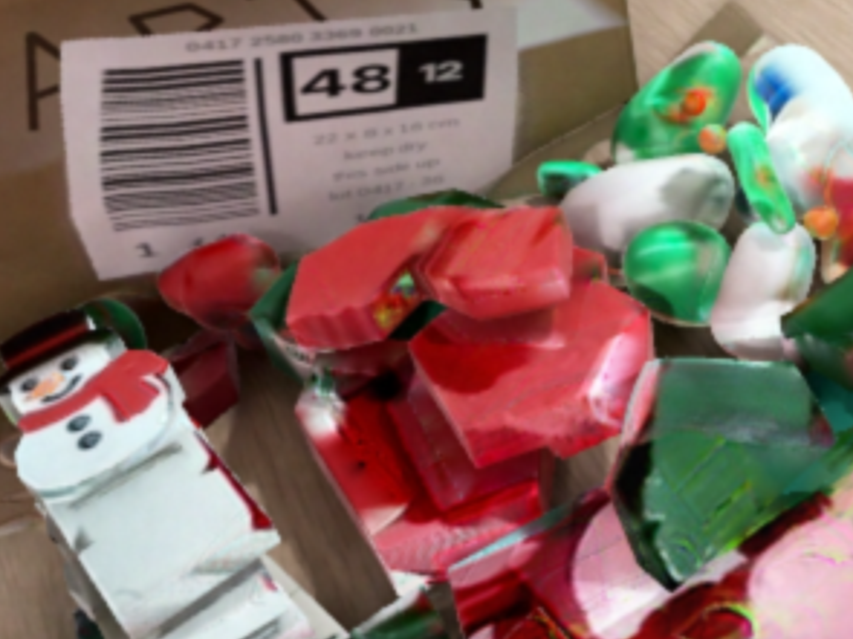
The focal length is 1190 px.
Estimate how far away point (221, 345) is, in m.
0.300
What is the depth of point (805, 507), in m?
0.240
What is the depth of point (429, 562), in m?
0.246
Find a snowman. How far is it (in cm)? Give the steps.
Position in the image: (102, 429)
Edges: (43, 509), (184, 413)
Span in the image = sqrt((184 - 43)^2 + (509 - 413)^2) = 171 px
Physical span: about 3.1 cm
Depth = focal length * physical span / span in the image = 1190 * 3.1 / 171 = 21.6 cm
